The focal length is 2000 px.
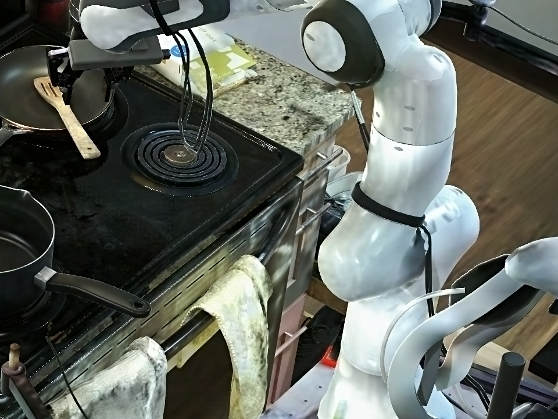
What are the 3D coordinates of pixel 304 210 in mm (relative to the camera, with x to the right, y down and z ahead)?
(46, 3, 3586)

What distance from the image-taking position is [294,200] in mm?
3277

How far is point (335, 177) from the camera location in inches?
155.42

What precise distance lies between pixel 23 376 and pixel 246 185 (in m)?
0.813

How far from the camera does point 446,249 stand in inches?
107.08

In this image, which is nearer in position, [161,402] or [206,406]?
[161,402]

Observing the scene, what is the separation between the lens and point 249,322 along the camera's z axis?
307.6 cm

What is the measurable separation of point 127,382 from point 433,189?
0.568 meters

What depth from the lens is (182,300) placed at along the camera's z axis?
3.082m

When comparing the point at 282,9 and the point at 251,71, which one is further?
the point at 251,71

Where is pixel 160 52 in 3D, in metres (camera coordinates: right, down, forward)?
(-0.172, -0.229, 2.908)

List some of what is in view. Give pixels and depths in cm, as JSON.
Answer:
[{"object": "pale yellow towel", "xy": [253, 282], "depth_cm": 311.4}, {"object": "wooden utensil", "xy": [87, 152], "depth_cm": 305.7}]

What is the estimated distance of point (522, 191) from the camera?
4808mm

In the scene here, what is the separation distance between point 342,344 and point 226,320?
0.845ft

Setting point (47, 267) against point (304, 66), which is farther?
point (304, 66)

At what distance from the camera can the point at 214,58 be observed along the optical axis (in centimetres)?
348.7

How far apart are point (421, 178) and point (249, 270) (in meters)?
0.566

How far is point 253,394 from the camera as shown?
3.110 meters
